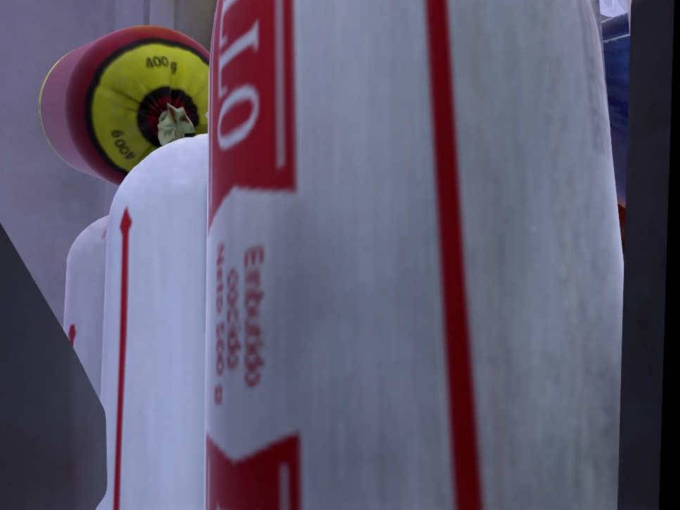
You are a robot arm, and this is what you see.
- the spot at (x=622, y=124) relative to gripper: Right 9.2 cm, then up 5.7 cm, then forward 14.9 cm.
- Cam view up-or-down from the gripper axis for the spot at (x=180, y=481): Down.
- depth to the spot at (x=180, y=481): 15.5 cm.
